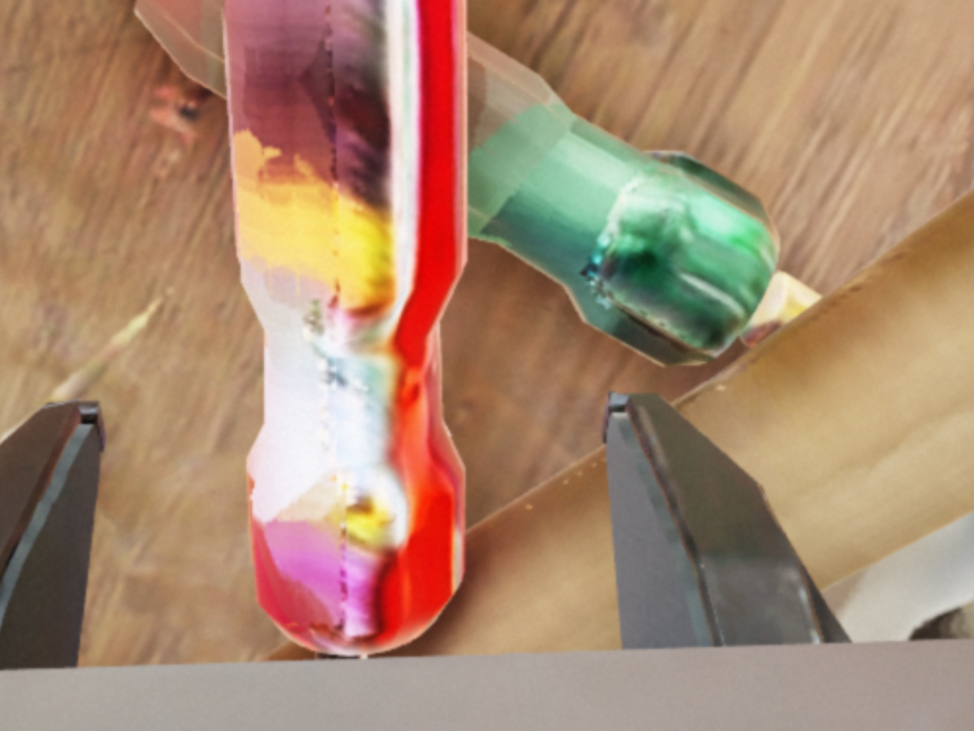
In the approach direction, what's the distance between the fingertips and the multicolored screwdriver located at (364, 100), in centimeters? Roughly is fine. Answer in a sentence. The forward offset of the multicolored screwdriver located at (364, 100) from the gripper's fingertips along the approach axis is 2 centimeters.
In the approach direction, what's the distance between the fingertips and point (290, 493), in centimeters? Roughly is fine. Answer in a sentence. The forward offset of point (290, 493) from the gripper's fingertips along the approach axis is 1 centimeter.
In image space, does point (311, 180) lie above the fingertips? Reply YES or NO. YES.
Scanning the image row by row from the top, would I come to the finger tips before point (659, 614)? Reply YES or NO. YES.
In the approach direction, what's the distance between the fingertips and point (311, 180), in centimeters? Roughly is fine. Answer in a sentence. The forward offset of point (311, 180) from the gripper's fingertips along the approach axis is 2 centimeters.
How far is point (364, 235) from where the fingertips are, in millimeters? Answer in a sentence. The separation between the fingertips and point (364, 235) measures 18 millimeters.
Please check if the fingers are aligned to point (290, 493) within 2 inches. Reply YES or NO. YES
